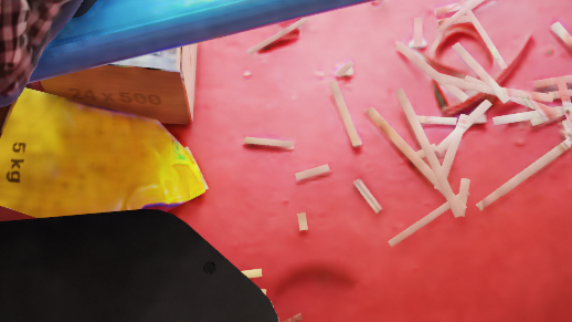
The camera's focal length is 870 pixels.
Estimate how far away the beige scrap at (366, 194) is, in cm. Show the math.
True span ≈ 5.2 cm
Edge pixels: (356, 180), (379, 211)
Span in pixels = √((379 − 356)² + (211 − 180)²) = 39 px
Distance from the camera = focal length × true span / span in pixels = 870 × 5.2 / 39 = 116.0 cm
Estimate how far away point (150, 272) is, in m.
0.916
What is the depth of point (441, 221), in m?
1.133
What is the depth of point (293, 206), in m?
1.180
